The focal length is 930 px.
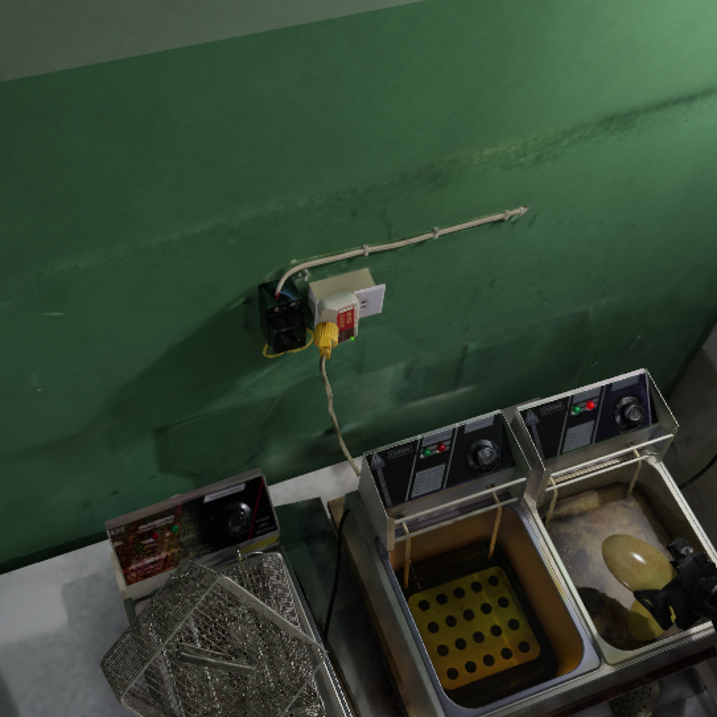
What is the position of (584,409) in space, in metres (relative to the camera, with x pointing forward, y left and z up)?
(1.597, -0.388, -0.089)

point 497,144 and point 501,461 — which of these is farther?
point 501,461

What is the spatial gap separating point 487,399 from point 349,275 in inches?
26.95

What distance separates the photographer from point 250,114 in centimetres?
113.0

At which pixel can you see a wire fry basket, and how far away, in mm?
[120, 688], 1128 mm

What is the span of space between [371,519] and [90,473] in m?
0.524

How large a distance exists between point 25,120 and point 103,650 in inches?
42.04

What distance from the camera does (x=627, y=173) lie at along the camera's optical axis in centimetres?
152.8

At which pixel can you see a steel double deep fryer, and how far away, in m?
(379, 588), 1.565 m

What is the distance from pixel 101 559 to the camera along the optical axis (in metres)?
1.807

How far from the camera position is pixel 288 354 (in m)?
1.598

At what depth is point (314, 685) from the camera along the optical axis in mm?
1242

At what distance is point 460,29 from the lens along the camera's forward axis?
1.144 m

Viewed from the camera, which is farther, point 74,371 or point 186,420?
point 186,420

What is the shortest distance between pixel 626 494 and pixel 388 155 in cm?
82.7

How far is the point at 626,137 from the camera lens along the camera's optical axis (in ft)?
4.751

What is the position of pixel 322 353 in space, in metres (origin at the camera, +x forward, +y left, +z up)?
(1.404, 0.054, 0.008)

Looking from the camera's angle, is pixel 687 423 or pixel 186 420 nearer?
pixel 186 420

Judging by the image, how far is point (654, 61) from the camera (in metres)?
1.325
